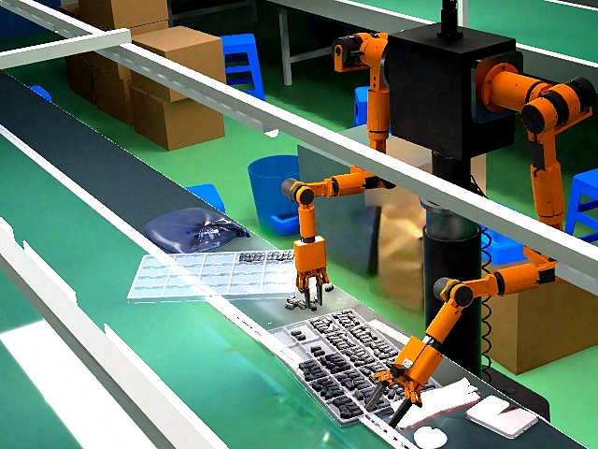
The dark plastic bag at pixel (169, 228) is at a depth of 354 centimeters.
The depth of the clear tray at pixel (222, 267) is 327 centimeters.
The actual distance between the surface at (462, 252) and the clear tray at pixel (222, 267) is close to 84 centimeters.
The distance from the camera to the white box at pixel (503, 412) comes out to 246 centimeters.
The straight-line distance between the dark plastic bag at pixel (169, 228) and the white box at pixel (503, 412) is 147 centimeters.
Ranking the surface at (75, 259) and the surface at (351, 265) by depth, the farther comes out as the surface at (351, 265).
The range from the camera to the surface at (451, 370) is 267 centimeters.
